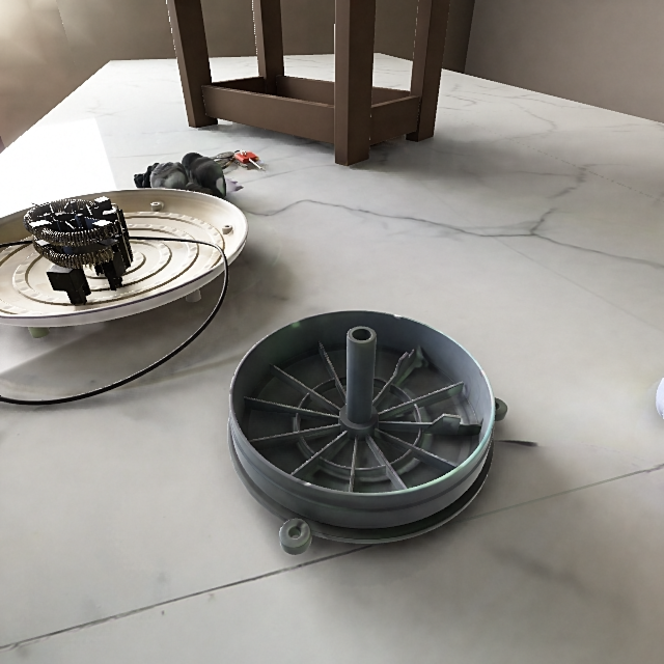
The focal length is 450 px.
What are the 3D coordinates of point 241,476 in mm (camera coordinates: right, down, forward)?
(-34, 55, 168)

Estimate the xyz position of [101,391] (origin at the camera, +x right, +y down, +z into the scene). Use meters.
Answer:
(-0.112, 0.029, 0.215)

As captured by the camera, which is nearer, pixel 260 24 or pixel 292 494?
pixel 292 494

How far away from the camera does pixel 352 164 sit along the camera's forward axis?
52.6 cm

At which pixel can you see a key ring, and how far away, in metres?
(243,162), 0.518 metres

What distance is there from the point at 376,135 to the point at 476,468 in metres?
0.481

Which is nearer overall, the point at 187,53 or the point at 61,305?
the point at 61,305

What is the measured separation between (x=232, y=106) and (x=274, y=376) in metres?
0.553

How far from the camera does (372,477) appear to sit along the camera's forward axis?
0.174 meters

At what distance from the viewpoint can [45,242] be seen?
0.841 ft

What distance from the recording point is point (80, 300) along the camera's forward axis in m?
0.266

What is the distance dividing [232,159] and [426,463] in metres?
0.464

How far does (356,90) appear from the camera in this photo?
48.2 centimetres

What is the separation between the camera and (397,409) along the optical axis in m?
0.199

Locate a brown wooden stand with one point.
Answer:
(289,100)

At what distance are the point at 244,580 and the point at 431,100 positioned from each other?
61.6 centimetres

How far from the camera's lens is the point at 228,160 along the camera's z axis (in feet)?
1.764

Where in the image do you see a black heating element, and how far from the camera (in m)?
(77, 236), 0.254 m

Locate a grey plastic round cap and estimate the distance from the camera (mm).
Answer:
(363, 462), 181 mm

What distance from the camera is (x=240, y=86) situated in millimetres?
716

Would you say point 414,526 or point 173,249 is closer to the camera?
point 414,526
